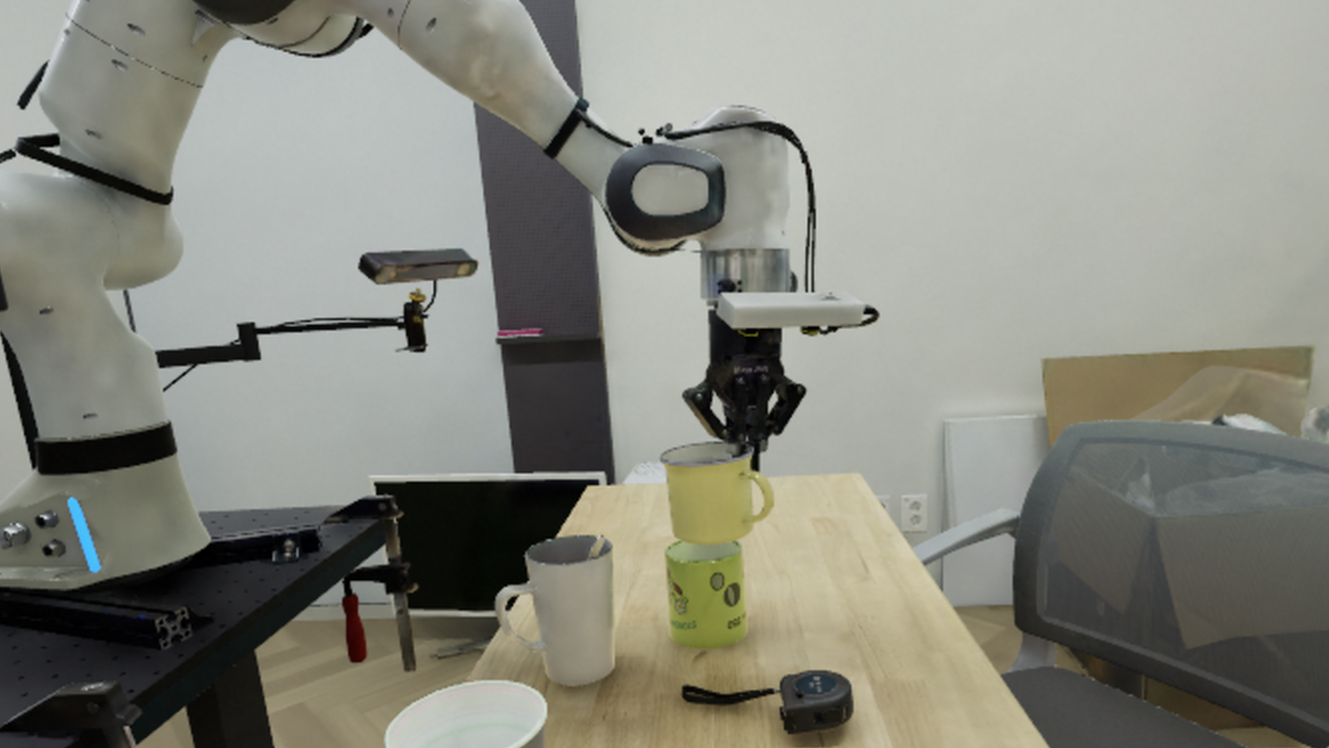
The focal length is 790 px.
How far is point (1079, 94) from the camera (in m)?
2.173
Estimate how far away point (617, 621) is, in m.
0.906
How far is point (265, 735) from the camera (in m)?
0.887
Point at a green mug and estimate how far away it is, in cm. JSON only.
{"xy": [691, 599], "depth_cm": 81.5}
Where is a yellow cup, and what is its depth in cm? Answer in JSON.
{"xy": [719, 504], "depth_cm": 77.5}
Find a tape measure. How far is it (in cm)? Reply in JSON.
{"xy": [814, 691], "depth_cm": 66.5}
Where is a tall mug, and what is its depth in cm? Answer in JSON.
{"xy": [575, 587], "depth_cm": 73.9}
